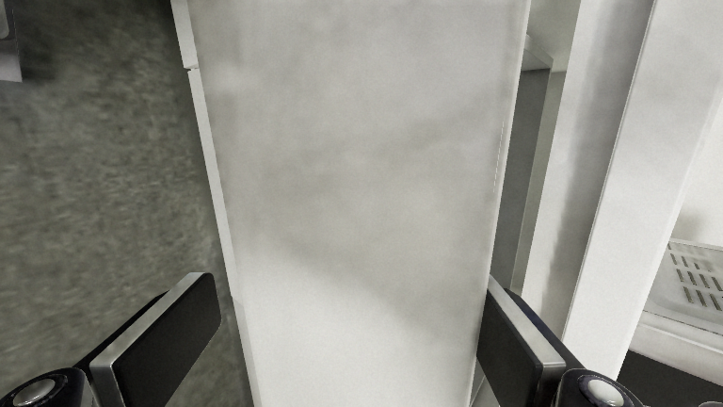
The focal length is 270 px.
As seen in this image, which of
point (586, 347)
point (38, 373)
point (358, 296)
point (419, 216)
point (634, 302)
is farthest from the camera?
point (38, 373)

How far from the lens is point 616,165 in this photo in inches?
7.07

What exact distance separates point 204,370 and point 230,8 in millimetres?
1121

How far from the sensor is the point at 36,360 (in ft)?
1.97

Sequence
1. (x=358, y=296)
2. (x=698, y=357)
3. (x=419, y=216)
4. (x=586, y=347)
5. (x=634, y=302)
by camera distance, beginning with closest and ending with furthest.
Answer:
(x=419, y=216), (x=358, y=296), (x=634, y=302), (x=586, y=347), (x=698, y=357)

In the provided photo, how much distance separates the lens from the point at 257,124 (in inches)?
4.82

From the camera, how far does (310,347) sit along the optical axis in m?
0.14

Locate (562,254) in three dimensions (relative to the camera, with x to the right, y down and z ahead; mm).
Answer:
(172, 44, 232)

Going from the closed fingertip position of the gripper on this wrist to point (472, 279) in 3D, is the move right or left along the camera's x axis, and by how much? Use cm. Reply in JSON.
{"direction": "right", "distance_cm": 3.7}

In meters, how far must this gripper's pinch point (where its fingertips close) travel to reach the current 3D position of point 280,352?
0.10

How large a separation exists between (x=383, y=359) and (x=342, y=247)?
0.05m

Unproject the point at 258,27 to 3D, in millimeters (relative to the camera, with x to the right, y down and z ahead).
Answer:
(-40, -68, 105)

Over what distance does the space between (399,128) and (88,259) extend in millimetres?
869

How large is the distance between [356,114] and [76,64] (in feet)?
2.63

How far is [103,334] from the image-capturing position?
2.232 feet

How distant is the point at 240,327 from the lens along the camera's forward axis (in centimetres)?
81.6

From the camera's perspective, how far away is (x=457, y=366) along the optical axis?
8.3 cm

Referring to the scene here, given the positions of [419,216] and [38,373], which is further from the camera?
[38,373]

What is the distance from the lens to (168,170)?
717 millimetres

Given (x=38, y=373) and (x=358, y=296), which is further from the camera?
(x=38, y=373)

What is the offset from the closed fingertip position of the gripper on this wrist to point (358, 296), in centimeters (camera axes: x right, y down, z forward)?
(0.5, 0.9, 0.1)

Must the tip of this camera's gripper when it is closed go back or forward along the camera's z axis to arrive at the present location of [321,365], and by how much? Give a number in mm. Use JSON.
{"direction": "forward", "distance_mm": 35}

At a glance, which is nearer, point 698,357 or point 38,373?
point 698,357

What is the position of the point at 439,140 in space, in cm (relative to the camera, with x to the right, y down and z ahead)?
(2.0, -1.6, 6.9)

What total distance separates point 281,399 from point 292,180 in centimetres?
17.1

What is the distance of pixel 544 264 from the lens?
0.24m

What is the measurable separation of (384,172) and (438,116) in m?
0.02
